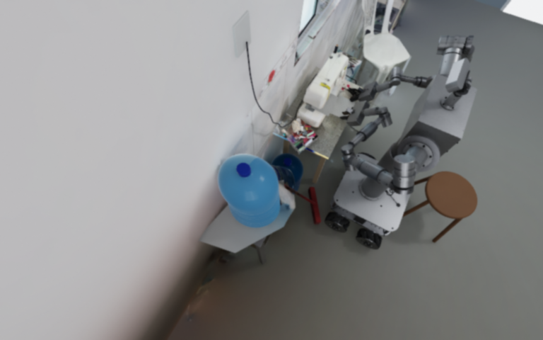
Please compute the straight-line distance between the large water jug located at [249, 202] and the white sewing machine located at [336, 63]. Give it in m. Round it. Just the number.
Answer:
1.0
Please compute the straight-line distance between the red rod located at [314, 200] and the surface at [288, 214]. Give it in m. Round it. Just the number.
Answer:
0.8
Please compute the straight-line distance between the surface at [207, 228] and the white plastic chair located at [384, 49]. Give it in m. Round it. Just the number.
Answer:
2.2
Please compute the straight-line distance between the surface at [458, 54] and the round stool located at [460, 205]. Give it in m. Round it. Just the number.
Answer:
1.0
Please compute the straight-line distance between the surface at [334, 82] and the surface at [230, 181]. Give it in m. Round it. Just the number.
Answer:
0.9
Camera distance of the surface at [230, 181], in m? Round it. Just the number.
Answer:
1.1
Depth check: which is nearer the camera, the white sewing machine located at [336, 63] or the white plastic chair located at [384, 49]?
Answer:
white sewing machine
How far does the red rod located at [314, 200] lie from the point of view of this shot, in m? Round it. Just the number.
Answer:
2.3
